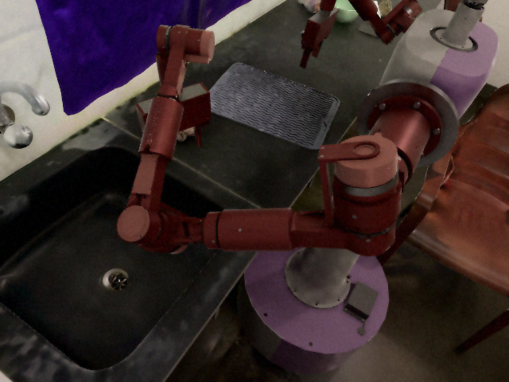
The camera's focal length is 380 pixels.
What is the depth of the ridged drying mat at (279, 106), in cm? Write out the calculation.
True size: about 40.4 cm
Edge pixels: (214, 83), (330, 125)
Size in the image = sqrt((330 - 214)^2 + (125 - 83)^2) = 123 px
Distance from the camera = focal length * true size / size in the image = 380 * 40.4 / 123 = 124.8 cm
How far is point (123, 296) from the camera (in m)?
0.959
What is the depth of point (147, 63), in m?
1.135
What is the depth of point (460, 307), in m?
1.804
